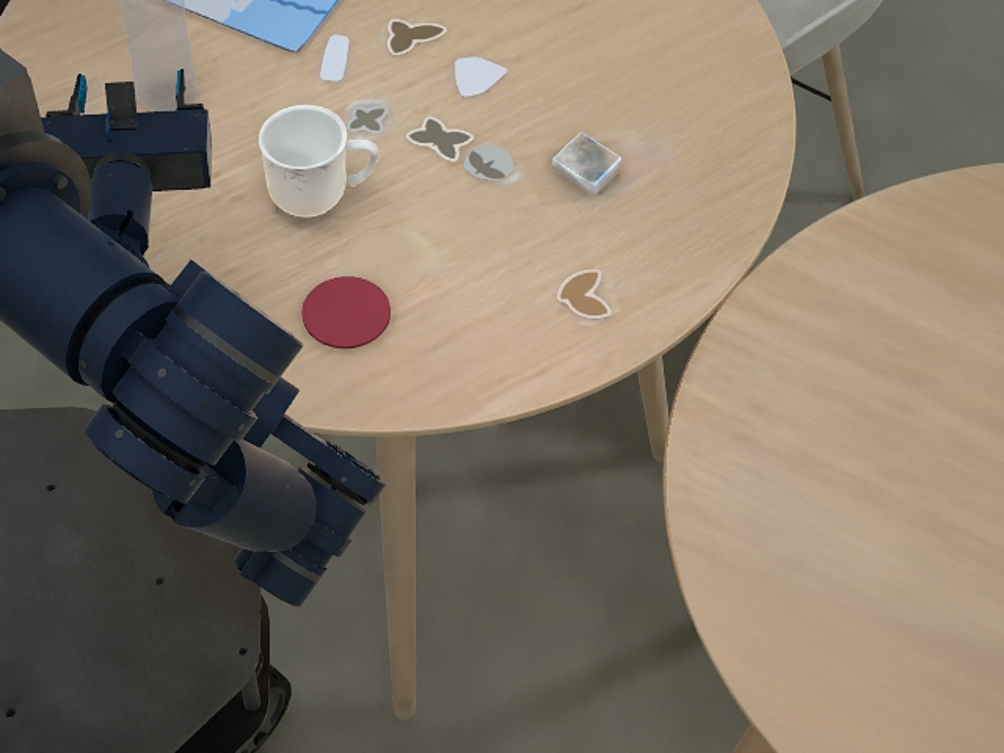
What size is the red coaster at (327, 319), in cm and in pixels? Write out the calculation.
True size ~ 9.4 cm
Opposite edges: (301, 312), (390, 312)
Size in pixels = 390 - 301 = 89 px
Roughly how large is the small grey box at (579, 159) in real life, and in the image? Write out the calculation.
True size ~ 6.6 cm
Opposite edges: (563, 148), (611, 180)
Size in pixels = sqrt((611 - 563)**2 + (180 - 148)**2) = 58 px
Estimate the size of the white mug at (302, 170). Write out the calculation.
True size ~ 11.8 cm
Opposite edges: (302, 105), (302, 216)
Size in pixels = 216 - 105 = 111 px
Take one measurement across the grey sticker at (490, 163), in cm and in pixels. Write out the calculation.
True size ~ 5.5 cm
Opposite edges: (464, 163), (512, 163)
Size in pixels = 512 - 464 = 48 px
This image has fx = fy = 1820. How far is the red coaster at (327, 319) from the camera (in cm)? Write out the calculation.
Depth = focal length * true size / size in pixels = 1820 * 9.4 / 89 = 192.2 cm
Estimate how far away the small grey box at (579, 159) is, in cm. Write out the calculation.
Depth = focal length * true size / size in pixels = 1820 * 6.6 / 58 = 207.1 cm
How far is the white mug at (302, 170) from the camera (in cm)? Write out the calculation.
Depth = focal length * true size / size in pixels = 1820 * 11.8 / 111 = 193.5 cm
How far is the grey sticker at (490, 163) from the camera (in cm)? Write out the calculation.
Depth = focal length * true size / size in pixels = 1820 * 5.5 / 48 = 208.5 cm
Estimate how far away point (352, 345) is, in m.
1.884
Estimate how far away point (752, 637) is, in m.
1.707
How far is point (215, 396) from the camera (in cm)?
130.2
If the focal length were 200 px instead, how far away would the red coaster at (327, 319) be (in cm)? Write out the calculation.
Depth = focal length * true size / size in pixels = 200 * 9.4 / 89 = 21.1 cm
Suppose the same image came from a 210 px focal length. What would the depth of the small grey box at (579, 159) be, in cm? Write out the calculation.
Depth = focal length * true size / size in pixels = 210 * 6.6 / 58 = 23.9 cm
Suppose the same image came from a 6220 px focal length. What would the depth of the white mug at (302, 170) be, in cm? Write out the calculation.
Depth = focal length * true size / size in pixels = 6220 * 11.8 / 111 = 661.2 cm
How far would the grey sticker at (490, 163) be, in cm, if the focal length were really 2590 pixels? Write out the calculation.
Depth = focal length * true size / size in pixels = 2590 * 5.5 / 48 = 296.8 cm
